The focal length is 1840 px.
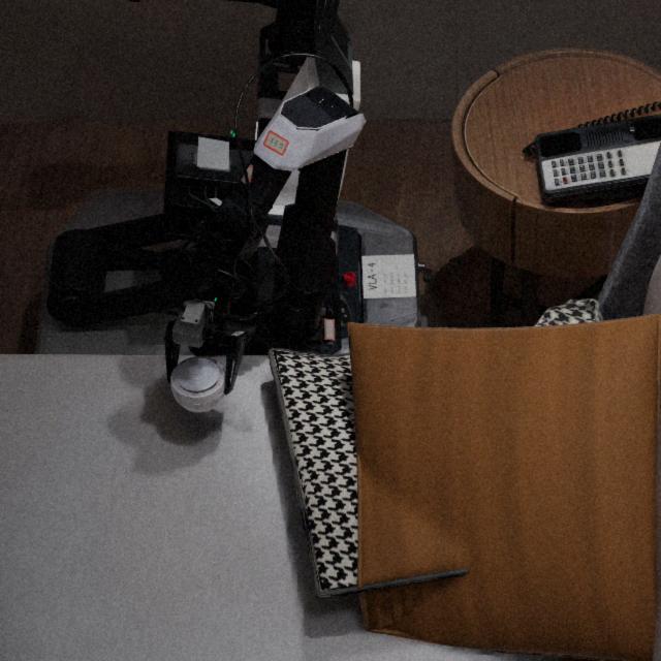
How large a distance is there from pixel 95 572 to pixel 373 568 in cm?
41.8

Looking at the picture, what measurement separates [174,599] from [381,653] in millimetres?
299

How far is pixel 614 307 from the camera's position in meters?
2.674

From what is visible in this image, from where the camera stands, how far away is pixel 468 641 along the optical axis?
2424 millimetres

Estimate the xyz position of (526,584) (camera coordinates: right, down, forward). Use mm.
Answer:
(251, 325, 2361)

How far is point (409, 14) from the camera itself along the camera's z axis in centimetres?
375.8

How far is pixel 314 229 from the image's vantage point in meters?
2.702

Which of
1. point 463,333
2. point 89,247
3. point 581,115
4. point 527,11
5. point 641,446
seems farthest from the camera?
point 527,11

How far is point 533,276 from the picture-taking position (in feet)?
10.261

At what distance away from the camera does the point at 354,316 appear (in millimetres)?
3278

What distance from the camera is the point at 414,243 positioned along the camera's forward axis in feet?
11.095

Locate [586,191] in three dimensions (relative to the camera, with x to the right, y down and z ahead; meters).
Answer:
(0.404, -0.220, 2.917)

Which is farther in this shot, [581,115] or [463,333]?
[581,115]

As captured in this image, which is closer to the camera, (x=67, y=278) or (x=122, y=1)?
(x=67, y=278)

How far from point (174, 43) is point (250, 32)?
0.545 feet

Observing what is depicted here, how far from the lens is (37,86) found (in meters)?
3.968

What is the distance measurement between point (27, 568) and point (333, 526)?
0.450 m
